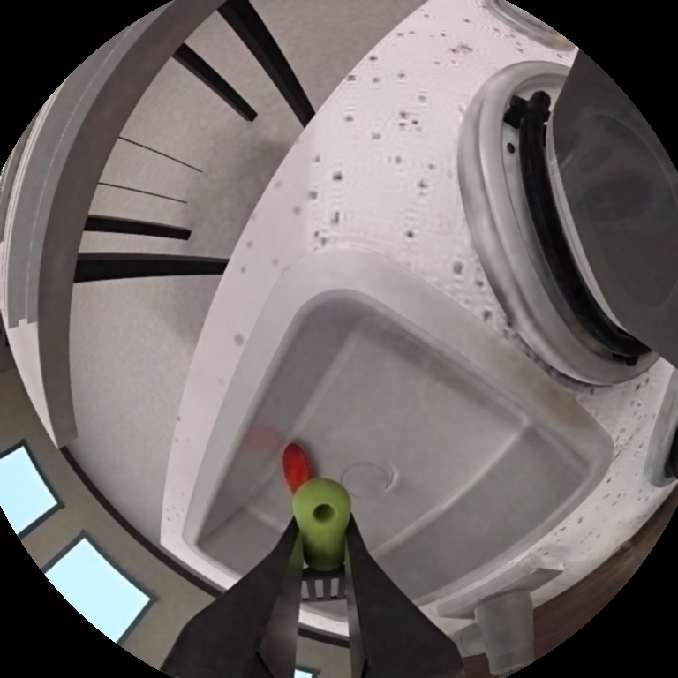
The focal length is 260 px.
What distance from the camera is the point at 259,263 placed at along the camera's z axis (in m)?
0.08

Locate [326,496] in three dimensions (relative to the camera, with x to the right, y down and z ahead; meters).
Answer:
(-0.004, 0.055, 0.080)

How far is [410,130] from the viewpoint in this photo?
64 mm

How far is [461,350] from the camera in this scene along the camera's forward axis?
0.07m

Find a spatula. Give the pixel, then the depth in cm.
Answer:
(319, 536), 7.7 cm

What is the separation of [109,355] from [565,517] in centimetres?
156.3

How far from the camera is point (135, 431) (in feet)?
3.41

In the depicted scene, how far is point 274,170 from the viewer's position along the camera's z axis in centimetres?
64.1

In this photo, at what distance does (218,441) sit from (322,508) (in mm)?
54

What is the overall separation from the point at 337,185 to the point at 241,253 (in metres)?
0.04

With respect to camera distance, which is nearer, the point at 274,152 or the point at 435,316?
the point at 435,316

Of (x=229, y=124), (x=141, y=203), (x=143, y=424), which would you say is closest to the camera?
(x=229, y=124)

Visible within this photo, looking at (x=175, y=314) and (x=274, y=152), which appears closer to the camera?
(x=274, y=152)

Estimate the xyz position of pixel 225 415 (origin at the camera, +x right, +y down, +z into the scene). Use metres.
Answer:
(-0.047, 0.032, 0.098)

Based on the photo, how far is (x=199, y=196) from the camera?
0.70 metres

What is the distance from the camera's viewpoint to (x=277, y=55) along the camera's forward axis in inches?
10.04

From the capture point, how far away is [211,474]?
0.361 feet

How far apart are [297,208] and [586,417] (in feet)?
0.45
